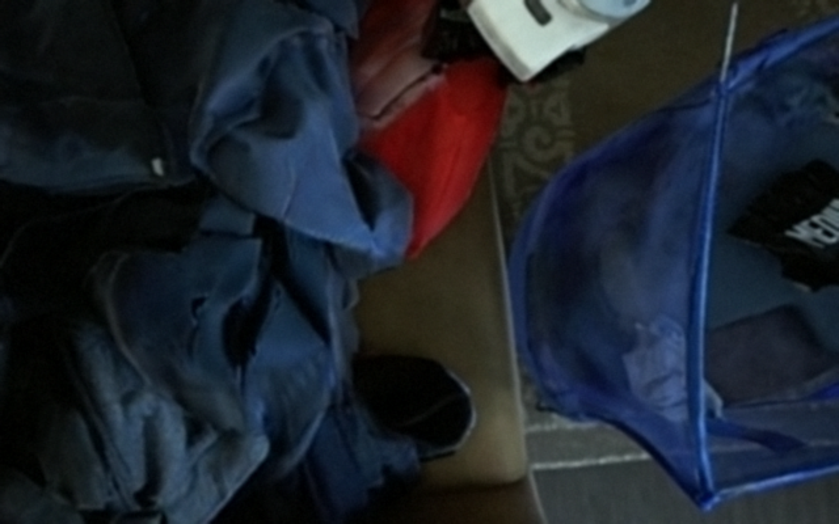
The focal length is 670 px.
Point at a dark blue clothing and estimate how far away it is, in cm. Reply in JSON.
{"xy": [142, 265], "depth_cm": 39.8}
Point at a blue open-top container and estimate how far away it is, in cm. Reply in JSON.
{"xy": [625, 324], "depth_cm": 54.4}
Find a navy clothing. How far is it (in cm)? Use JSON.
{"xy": [319, 473], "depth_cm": 53.3}
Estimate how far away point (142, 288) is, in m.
0.40
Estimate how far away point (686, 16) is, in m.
1.12
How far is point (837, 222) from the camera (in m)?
0.58
